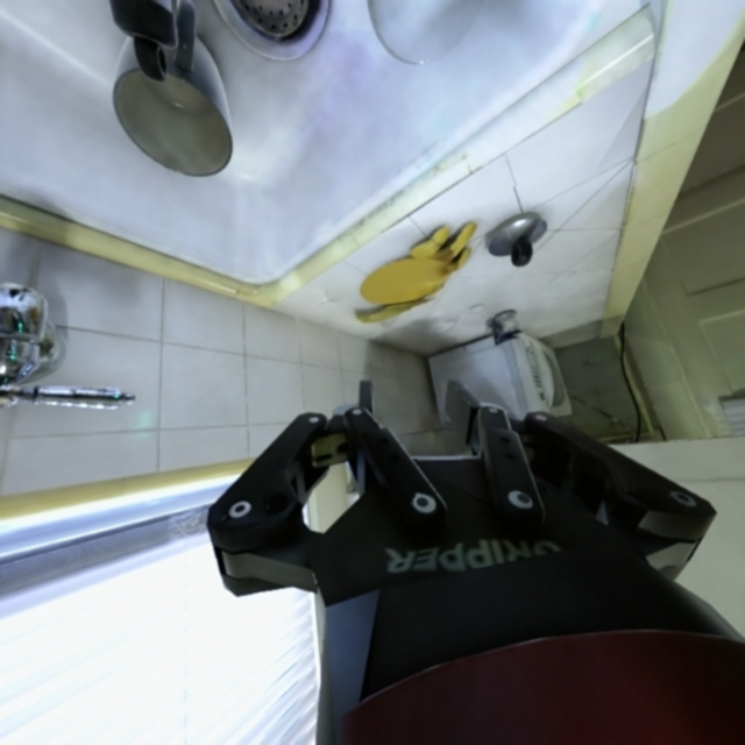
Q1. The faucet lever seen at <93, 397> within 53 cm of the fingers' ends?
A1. Yes.

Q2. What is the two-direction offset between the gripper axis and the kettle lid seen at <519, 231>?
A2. Right 17.7 cm, up 11.5 cm.

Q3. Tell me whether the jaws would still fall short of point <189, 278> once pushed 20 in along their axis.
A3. No.

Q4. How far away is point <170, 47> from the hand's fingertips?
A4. 28.9 cm.

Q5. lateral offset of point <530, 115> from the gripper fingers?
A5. Right 12.4 cm.

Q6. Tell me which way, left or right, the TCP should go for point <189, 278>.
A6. Left.

